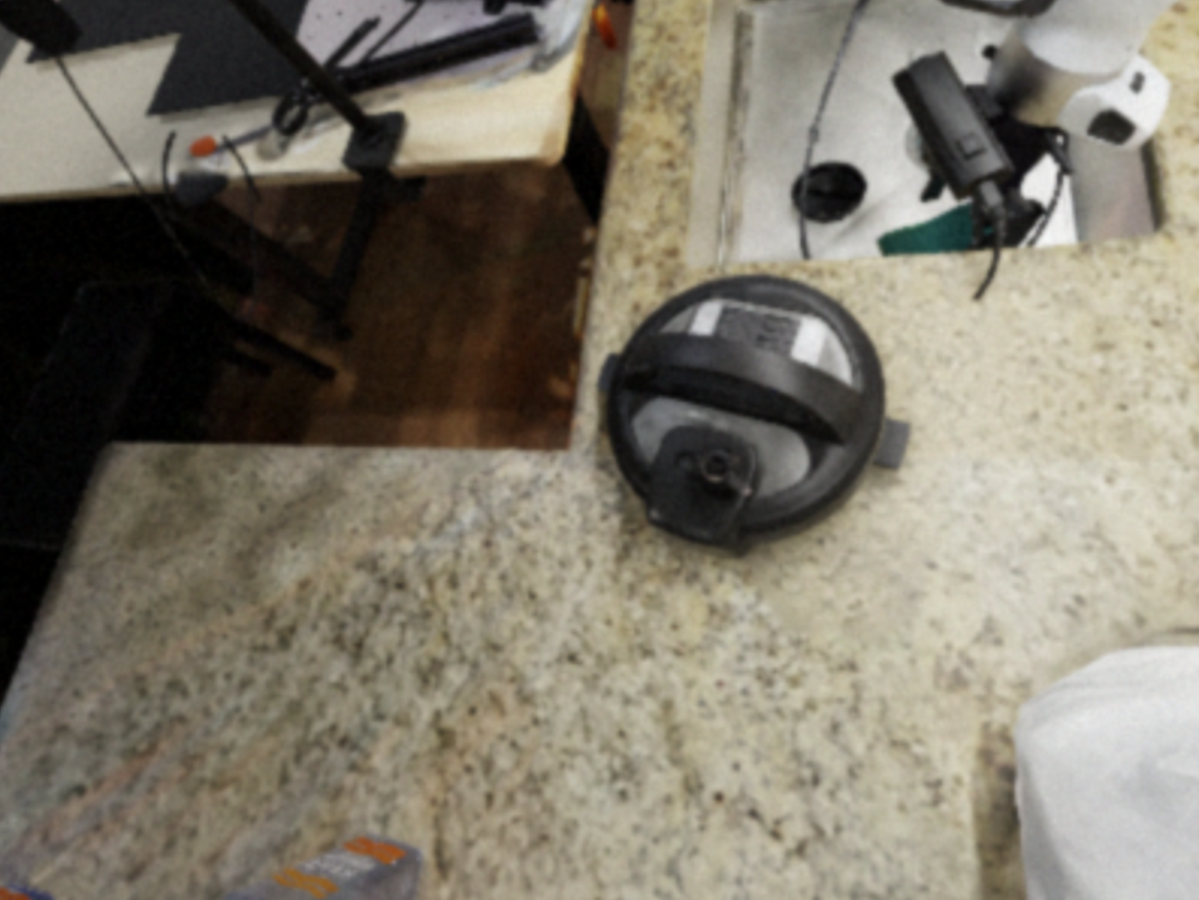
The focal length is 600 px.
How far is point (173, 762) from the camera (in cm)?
53.4
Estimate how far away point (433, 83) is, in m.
0.809
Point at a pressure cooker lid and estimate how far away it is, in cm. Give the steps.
Location: (795, 348)
Endpoints: (622, 472), (875, 346)
Size in pixels = √((875 − 622)² + (472 − 346)²) = 283 px
True size ≈ 21.6 cm
Distance from the camera = focal length × true size ÷ size in pixels = 600 × 21.6 ÷ 283 = 45.8 cm
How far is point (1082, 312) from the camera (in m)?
0.461
